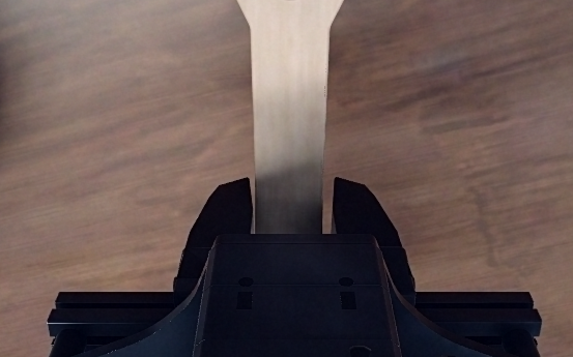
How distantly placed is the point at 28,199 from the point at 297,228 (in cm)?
13.7

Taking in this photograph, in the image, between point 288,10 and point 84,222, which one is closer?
point 288,10

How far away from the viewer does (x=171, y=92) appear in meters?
0.26

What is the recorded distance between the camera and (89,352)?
0.14 meters

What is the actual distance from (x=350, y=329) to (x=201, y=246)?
0.06 meters

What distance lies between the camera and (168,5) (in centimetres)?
24.7

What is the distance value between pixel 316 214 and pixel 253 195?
99mm

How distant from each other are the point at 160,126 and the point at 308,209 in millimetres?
101

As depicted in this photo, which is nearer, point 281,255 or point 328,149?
point 281,255

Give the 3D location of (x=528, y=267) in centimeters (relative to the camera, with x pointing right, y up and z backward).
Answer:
(9.4, -3.4, -29.5)

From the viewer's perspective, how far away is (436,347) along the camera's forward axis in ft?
0.44

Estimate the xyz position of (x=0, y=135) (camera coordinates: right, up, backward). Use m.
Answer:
(-0.101, 0.015, -0.270)

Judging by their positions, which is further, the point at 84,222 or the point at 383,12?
the point at 84,222

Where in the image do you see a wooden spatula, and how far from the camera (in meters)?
(297, 206), 0.182 meters

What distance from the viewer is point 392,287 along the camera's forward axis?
0.417 feet

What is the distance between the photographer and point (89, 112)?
265mm

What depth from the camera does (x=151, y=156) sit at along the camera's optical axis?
10.76 inches

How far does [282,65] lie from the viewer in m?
0.17
